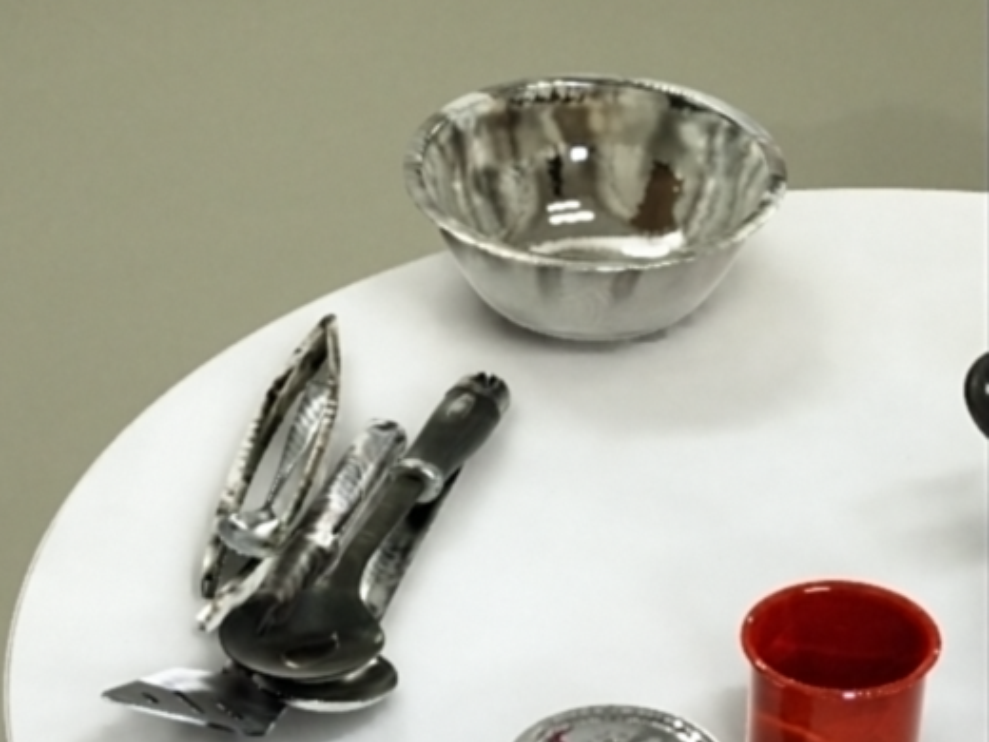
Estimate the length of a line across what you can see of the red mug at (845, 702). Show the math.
Real size ≈ 8.1 cm
Edges: (747, 702), (923, 702)
Size in pixels = 923 - 747 = 176 px
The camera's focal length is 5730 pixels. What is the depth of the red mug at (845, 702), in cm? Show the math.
Distance from the camera = focal length · real size / size in pixels = 5730 · 8.1 / 176 = 263.7 cm
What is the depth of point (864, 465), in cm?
290.1
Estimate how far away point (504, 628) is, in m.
2.783
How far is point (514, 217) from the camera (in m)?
3.071
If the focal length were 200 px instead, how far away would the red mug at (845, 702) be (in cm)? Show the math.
Distance from the camera = focal length · real size / size in pixels = 200 · 8.1 / 176 = 9.2 cm
